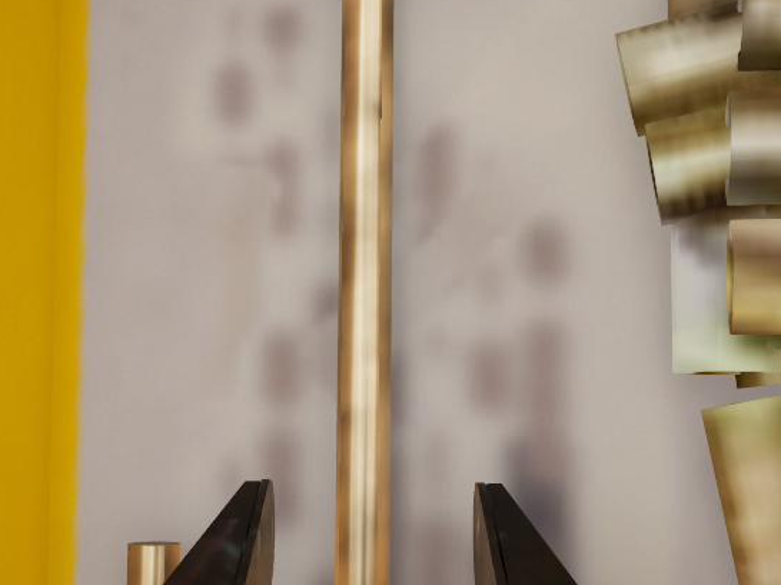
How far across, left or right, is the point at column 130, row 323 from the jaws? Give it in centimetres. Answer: Left 2.3 centimeters.
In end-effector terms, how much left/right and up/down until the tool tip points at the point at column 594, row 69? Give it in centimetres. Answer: Right 2.0 centimeters, then up 3.0 centimeters.
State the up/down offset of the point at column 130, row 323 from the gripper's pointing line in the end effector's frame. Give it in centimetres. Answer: Up 0.6 centimeters.
